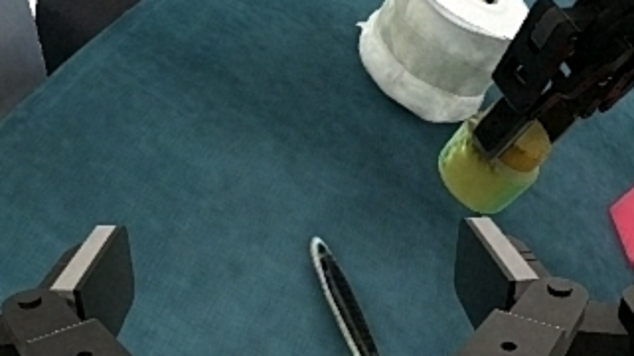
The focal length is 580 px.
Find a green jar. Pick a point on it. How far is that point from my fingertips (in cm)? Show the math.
Where the fingertips would meet: at (293, 247), depth ≈ 15.3 cm
Green jar: at (465, 178), depth ≈ 34.3 cm
Ahead = object depth - fingertip depth = 34.3 - 15.3 = 19.0 cm
Right of the fingertips ≈ 10.3 cm
Down from the fingertips ≈ -1.5 cm
Total distance = √(ahead² + right² + down²) = √(19.0² + 10.3² + (-1.5)²) = 21.7 cm
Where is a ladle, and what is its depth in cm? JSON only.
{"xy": [364, 353], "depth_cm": 31.0}
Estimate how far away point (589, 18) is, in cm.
24.6
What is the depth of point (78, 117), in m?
0.354
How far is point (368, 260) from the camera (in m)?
0.377
